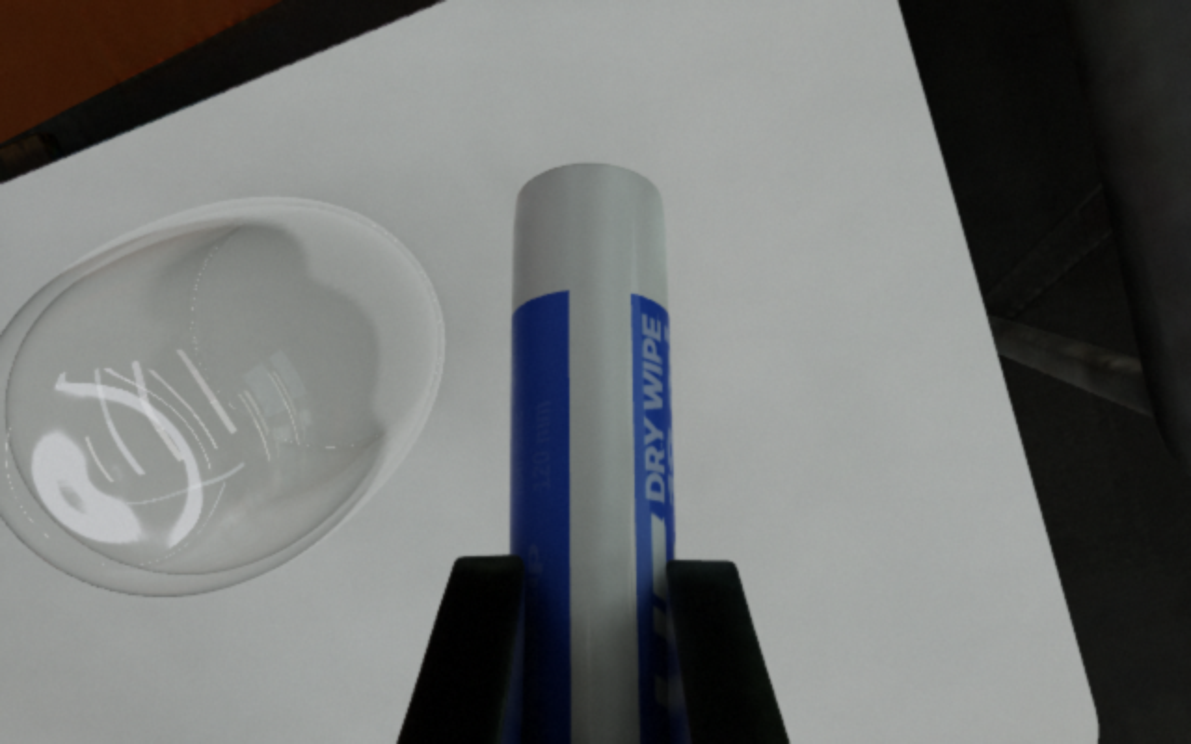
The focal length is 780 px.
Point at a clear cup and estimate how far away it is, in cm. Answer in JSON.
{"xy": [129, 371], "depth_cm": 13.5}
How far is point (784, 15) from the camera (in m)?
0.229
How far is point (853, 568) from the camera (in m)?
0.279
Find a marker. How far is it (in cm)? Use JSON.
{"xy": [615, 287], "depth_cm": 8.3}
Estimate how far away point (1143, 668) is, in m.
1.036
